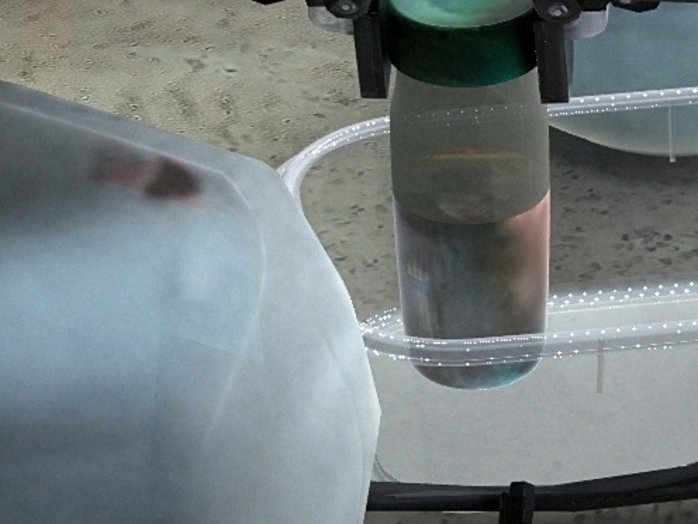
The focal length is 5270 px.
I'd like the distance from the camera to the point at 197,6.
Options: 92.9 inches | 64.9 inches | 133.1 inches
64.9 inches

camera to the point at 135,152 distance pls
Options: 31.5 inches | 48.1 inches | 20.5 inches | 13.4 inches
31.5 inches

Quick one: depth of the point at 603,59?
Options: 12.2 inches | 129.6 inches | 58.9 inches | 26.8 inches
58.9 inches

